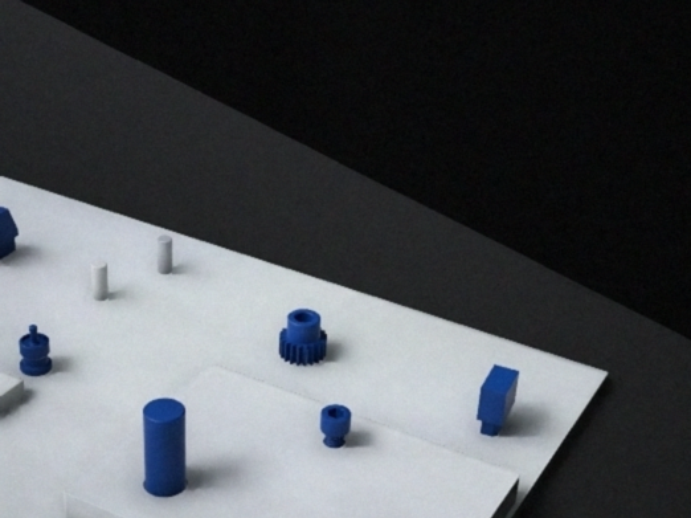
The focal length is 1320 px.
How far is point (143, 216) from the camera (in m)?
0.743
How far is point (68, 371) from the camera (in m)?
0.598
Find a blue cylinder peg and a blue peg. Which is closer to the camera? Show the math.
Blue cylinder peg: pixel (172, 464), depth ≈ 50.3 cm
Blue peg: pixel (498, 403), depth ≈ 57.1 cm
Comparison: 50.3 < 57.1
Closer: blue cylinder peg
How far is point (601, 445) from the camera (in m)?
0.595
